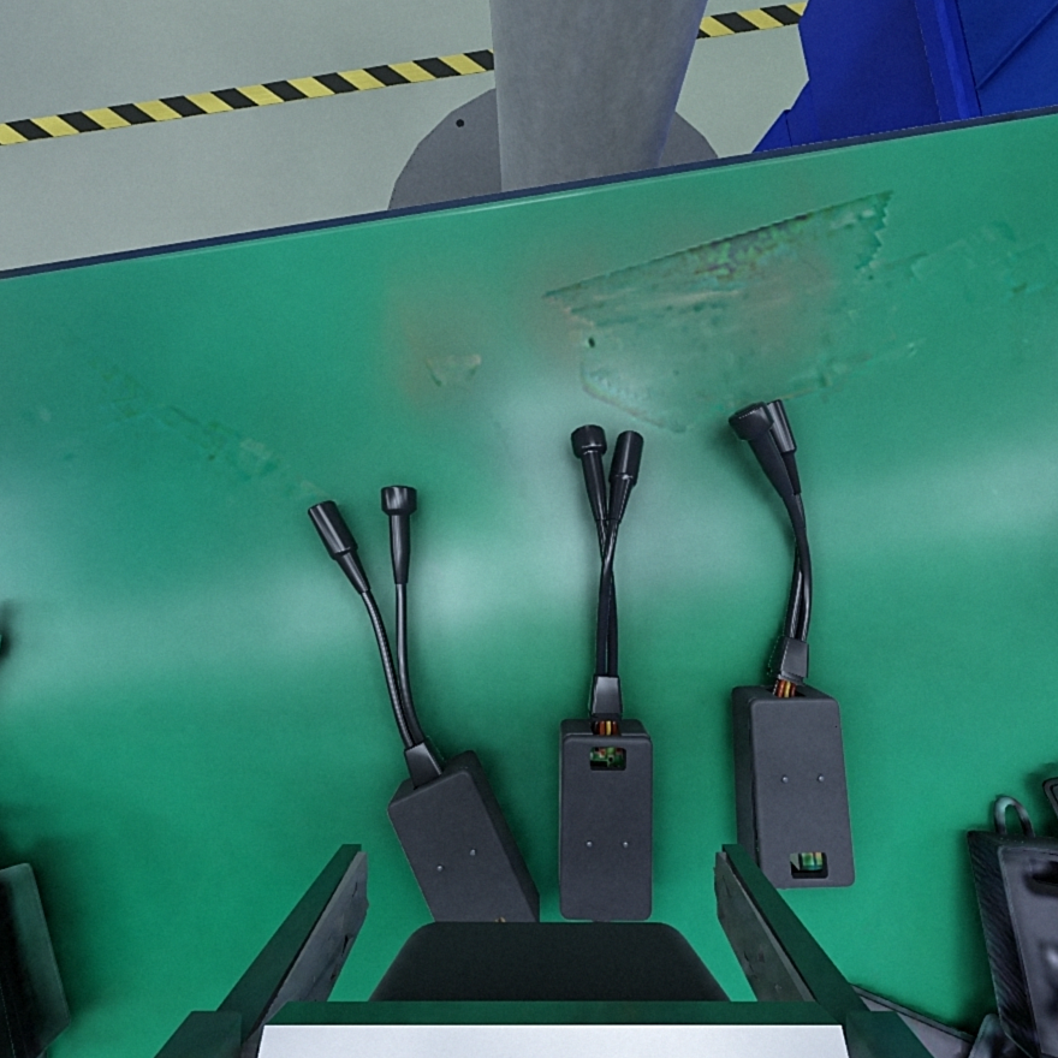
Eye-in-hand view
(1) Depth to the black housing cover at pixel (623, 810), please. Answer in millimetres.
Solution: 158 millimetres
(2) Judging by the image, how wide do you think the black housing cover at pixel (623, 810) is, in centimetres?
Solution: 3.5 centimetres
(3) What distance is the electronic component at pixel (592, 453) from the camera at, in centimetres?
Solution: 16.8 centimetres
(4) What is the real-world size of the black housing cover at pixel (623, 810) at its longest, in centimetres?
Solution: 6.8 centimetres
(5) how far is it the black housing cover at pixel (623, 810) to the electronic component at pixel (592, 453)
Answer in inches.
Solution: 5.4 inches
